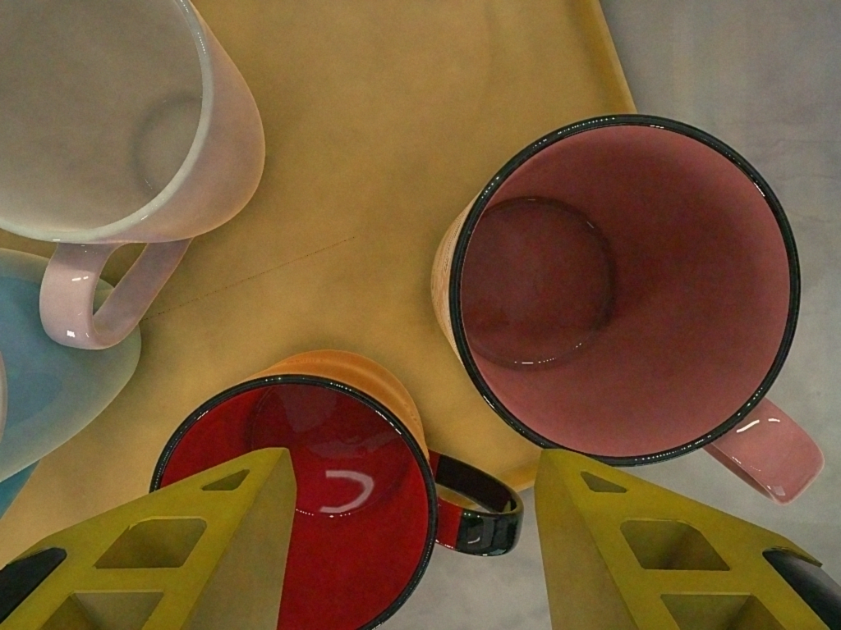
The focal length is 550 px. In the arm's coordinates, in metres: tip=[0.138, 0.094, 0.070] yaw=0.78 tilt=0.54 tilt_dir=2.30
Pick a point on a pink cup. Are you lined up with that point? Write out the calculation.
Pink cup: at (650, 342)
Going straight down, the gripper lands at: (409, 345)
Offset right in the picture ≈ 0.087 m
Offset up in the picture ≈ 0.008 m
Picture right, in the arm's axes = (cos(yaw), sin(yaw)) = (cos(0.78), sin(0.78)) = (0.711, 0.703)
Picture up, in the arm's axes = (-sin(yaw), cos(yaw)) = (-0.703, 0.711)
Move = offset right * picture right + offset up * picture up = 0.087 * (0.711, 0.703) + 0.008 * (-0.703, 0.711) = (0.056, 0.067) m
Goal = tip + move = (0.138, 0.094) + (0.056, 0.067) = (0.194, 0.161) m
Distance to move = sqrt(0.056^2 + 0.067^2) = 0.087 m
Lined up (within 0.02 m)? 0.087 >= 0.02, so no
